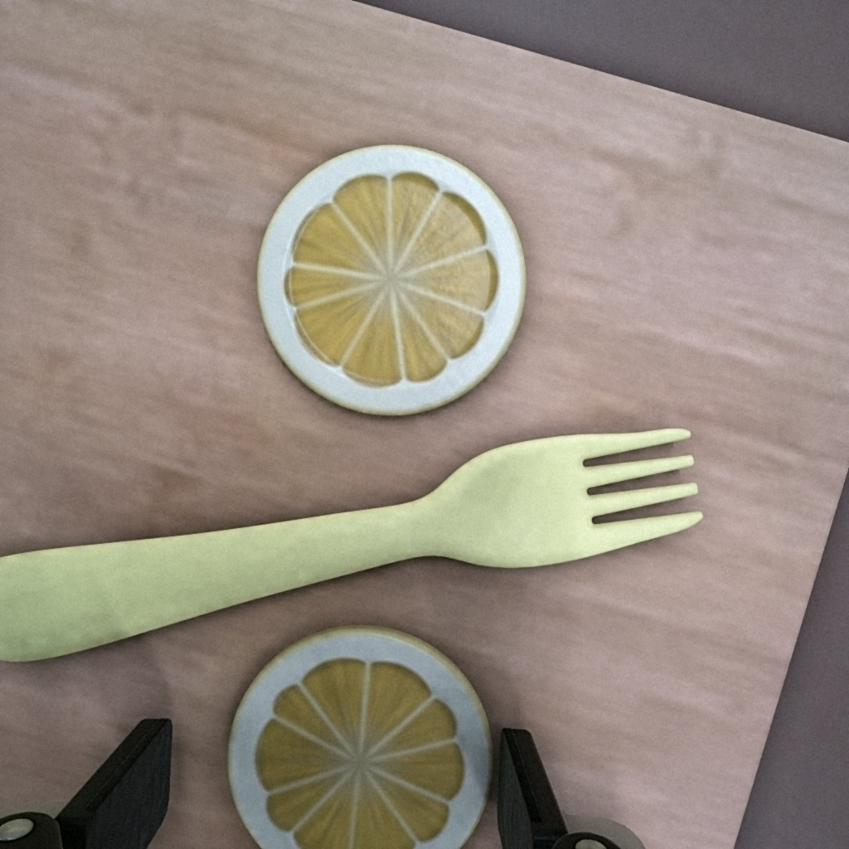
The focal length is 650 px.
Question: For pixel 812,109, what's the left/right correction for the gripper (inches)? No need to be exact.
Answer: About 4 inches right.

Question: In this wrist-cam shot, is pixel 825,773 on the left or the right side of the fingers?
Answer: My answer: right.

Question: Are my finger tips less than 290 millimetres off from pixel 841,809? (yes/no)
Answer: Yes.

